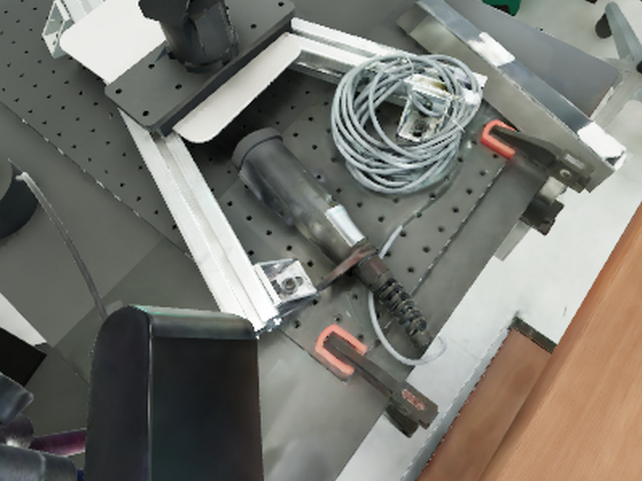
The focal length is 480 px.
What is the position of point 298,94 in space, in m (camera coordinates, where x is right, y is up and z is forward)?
(-0.025, 0.161, 0.514)

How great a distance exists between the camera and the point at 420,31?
54.3cm

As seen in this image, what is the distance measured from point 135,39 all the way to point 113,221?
0.640 feet

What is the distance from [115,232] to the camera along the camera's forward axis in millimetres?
472

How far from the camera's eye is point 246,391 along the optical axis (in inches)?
4.85

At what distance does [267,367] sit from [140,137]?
246mm

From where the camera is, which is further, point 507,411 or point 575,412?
point 507,411

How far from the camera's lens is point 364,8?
57.5 cm

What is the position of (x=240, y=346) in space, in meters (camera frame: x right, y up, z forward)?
(-0.021, -0.027, 0.126)

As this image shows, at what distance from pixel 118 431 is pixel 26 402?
147mm

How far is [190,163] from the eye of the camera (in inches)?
17.30

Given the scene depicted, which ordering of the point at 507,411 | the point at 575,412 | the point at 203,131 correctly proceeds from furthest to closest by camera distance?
the point at 507,411 > the point at 203,131 > the point at 575,412

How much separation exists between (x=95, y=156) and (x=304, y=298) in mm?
272

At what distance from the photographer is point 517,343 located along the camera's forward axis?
1.084 metres

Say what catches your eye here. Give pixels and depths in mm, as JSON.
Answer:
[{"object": "coiled grey cable", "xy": [383, 153], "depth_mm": 459}]

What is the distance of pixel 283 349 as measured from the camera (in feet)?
1.390

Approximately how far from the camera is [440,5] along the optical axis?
0.554 metres

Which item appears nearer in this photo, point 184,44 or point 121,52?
point 184,44
